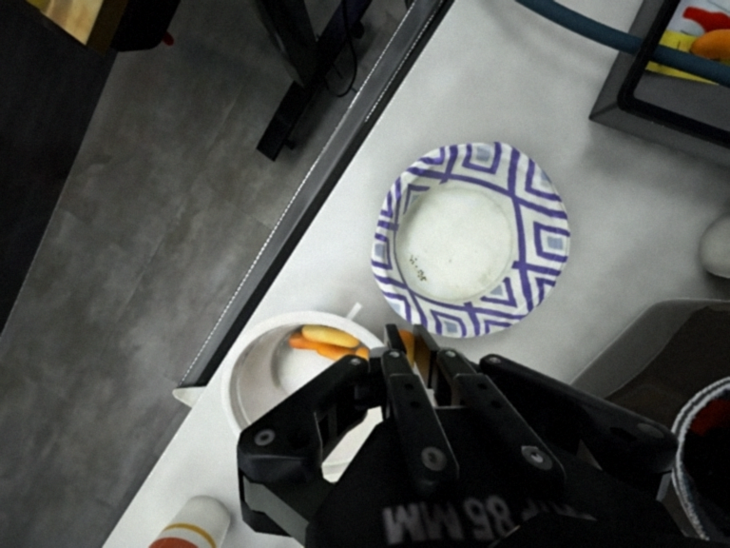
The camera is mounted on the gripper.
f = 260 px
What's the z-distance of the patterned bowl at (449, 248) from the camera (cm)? Around 23.4 centimetres.
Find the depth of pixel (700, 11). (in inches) Around 7.3 inches.
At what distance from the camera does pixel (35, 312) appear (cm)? Around 123.2 centimetres.
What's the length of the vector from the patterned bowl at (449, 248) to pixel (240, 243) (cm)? Around 108.5 centimetres.
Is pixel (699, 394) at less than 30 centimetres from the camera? Yes.
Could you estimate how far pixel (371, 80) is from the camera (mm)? Around 260 millimetres.
